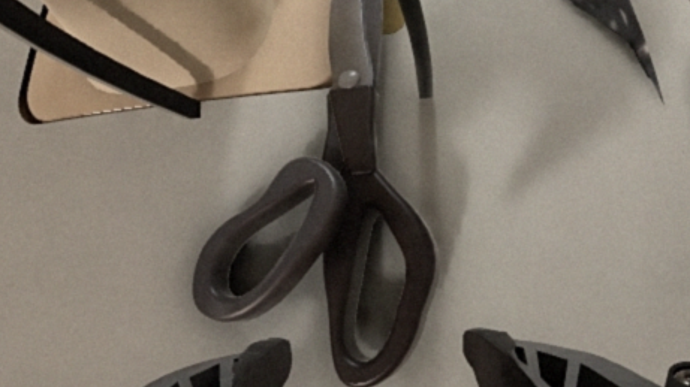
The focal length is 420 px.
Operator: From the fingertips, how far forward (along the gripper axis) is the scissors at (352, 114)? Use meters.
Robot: 0.050 meters
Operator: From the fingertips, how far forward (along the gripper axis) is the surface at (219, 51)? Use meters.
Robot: 0.067 meters
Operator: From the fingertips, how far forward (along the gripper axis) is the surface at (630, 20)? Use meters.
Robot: 0.084 meters
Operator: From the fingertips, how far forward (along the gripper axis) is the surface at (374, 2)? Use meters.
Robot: 0.076 meters
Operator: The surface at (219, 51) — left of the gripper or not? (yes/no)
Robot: yes
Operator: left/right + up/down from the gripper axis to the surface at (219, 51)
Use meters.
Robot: left: 0.064 meters, up: 0.103 meters
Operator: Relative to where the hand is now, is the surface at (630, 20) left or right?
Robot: right
